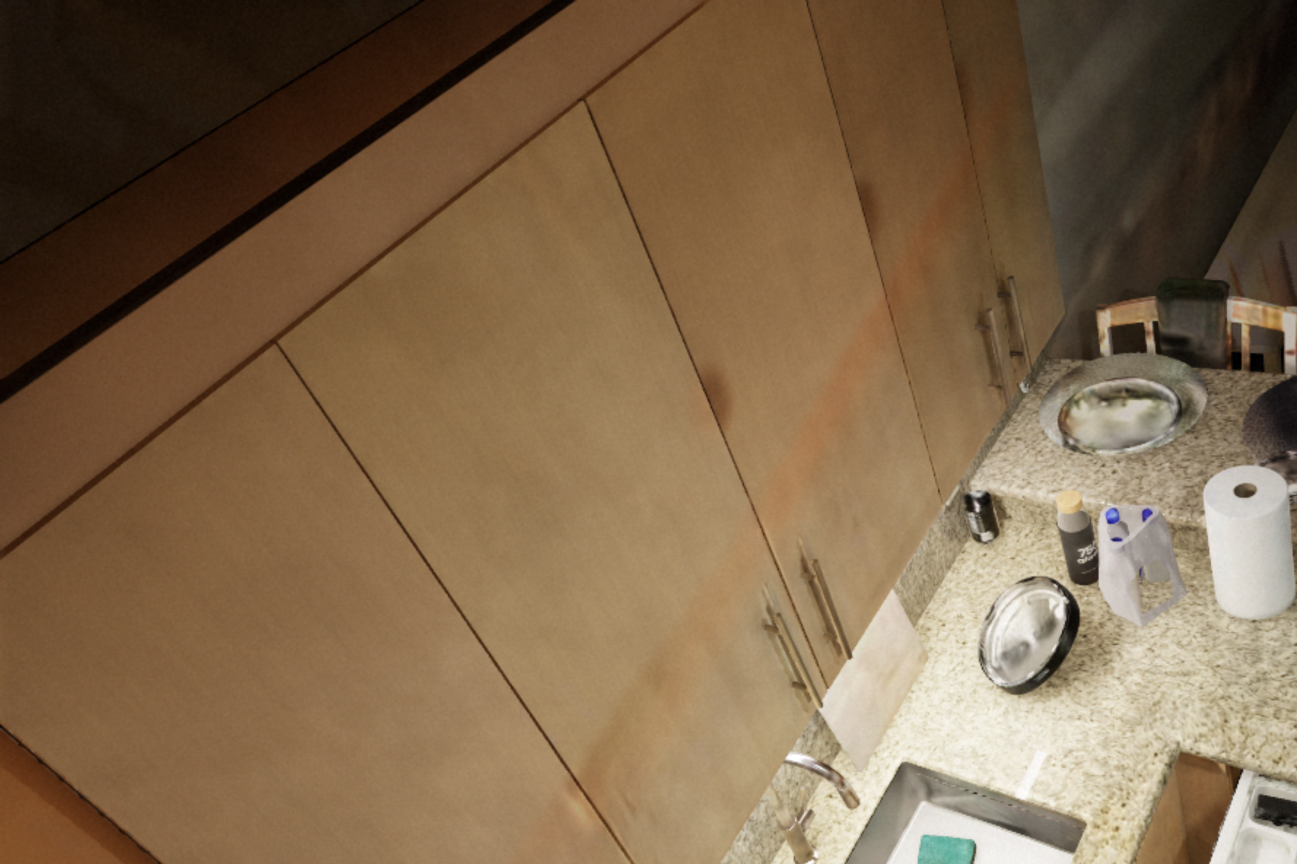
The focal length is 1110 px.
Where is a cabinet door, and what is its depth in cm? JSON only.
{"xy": [644, 572], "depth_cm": 127.0}
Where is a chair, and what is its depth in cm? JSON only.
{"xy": [1183, 315], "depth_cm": 269.4}
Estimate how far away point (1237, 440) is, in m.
2.423
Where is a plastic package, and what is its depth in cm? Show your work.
Pixel: (1128, 549)
Opposite edges: (1119, 505), (1151, 620)
Size in pixels = sqrt((1151 - 1119)**2 + (620 - 505)**2) = 119 px
Actual size ~ 24.2 cm
Depth = focal length * actual size / size in pixels = 1110 * 24.2 / 119 = 225.7 cm
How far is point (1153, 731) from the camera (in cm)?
208.5
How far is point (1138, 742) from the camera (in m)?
2.079
